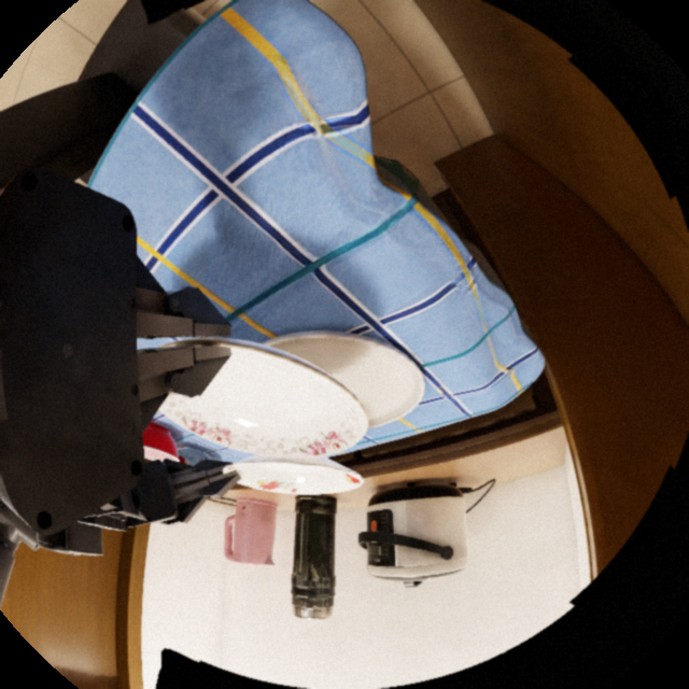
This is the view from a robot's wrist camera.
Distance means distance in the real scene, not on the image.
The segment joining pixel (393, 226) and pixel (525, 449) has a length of 440 mm.
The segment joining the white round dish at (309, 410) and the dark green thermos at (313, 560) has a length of 574 mm.
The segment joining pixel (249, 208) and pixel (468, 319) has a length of 198 mm.
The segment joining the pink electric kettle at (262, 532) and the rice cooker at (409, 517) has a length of 546 mm.
